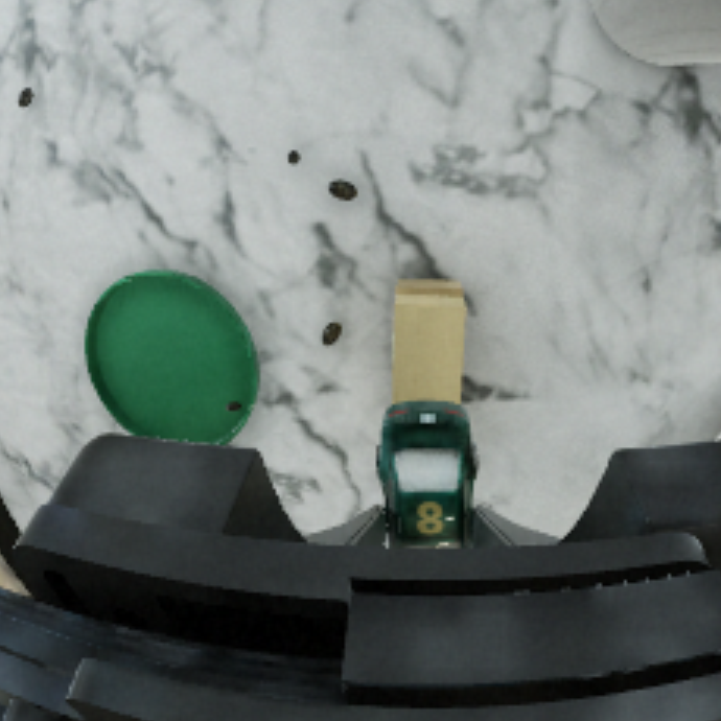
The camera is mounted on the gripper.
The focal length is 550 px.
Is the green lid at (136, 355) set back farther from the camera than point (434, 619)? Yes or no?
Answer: yes
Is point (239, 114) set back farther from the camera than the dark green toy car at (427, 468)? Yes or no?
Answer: yes
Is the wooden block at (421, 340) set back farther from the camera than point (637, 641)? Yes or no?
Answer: yes
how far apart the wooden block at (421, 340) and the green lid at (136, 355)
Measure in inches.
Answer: 5 in
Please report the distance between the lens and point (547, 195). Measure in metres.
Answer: 0.20 m
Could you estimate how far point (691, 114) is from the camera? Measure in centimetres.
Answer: 18 cm
